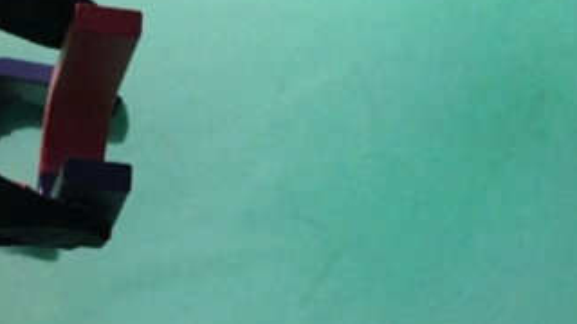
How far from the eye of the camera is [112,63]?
2.557 feet

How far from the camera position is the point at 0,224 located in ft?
2.366

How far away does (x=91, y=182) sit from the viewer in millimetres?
741

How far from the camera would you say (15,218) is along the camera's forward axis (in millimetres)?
728

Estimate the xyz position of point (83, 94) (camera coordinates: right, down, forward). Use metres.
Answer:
(-0.065, -0.022, 0.804)

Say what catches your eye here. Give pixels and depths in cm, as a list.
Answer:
- magnet [100,65]: 78.1 cm

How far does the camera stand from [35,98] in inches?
38.42

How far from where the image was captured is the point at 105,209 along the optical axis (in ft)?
2.487

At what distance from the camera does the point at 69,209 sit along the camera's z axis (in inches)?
29.44

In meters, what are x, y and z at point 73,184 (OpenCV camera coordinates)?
(-0.063, 0.007, 0.740)

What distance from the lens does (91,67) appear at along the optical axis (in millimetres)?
783
